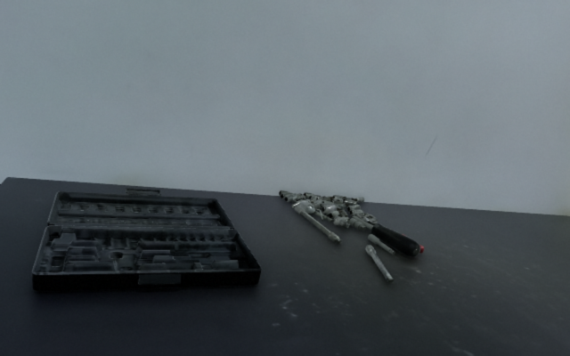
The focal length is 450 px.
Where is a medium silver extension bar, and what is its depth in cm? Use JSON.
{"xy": [376, 259], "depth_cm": 61.9}
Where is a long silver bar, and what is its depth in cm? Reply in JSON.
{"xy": [300, 211], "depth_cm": 76.3}
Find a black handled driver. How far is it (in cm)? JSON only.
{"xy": [401, 244], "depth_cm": 66.7}
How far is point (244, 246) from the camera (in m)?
0.558
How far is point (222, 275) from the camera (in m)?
0.483
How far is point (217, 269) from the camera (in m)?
0.481
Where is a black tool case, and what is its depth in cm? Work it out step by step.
Position in the image: (180, 231)
Edges: (40, 241), (240, 235)
Span in pixels = √((240 − 40)² + (241 − 235)²) = 200 px
Physical span ≈ 23.1 cm
Distance = focal length × physical span ÷ span in pixels = 450 × 23.1 ÷ 200 = 52.0 cm
